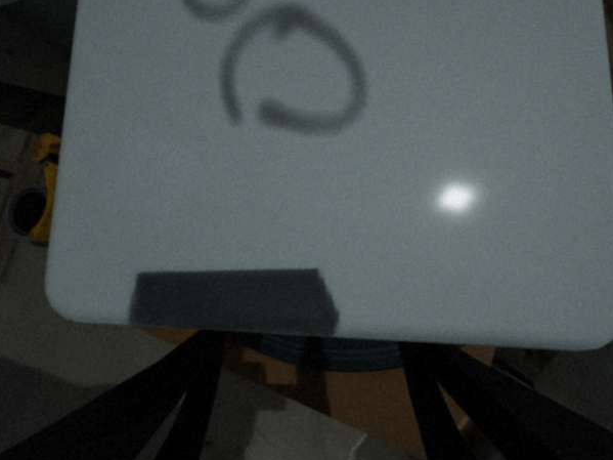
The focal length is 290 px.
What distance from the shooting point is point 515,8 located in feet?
0.221

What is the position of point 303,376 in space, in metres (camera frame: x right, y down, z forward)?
(-0.003, 0.126, 0.250)

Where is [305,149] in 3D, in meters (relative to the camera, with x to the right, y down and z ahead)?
(0.000, -0.020, 0.071)

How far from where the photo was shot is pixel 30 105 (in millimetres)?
528

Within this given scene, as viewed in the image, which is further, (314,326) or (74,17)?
(74,17)

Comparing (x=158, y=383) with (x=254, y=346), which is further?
(x=254, y=346)

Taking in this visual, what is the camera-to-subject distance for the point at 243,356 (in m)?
0.259

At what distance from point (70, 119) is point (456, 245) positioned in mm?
108

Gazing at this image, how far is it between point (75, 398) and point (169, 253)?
57.0cm

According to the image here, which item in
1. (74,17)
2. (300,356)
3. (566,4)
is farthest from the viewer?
(74,17)

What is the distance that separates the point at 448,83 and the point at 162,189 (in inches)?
2.97

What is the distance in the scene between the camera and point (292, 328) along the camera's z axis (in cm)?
6.8

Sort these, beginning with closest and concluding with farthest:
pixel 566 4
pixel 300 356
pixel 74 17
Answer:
1. pixel 566 4
2. pixel 300 356
3. pixel 74 17

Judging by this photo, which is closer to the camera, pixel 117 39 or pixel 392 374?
pixel 117 39

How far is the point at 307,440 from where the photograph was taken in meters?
0.404

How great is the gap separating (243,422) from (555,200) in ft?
1.566

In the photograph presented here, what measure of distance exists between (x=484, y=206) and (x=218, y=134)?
0.216 feet

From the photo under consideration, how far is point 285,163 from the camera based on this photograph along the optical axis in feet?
0.233

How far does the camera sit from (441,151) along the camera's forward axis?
6.6 cm

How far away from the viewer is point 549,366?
22.0 cm

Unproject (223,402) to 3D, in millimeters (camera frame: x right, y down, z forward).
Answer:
(-122, 252, 424)

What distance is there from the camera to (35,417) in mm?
462

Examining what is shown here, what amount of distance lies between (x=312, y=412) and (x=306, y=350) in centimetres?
23.1
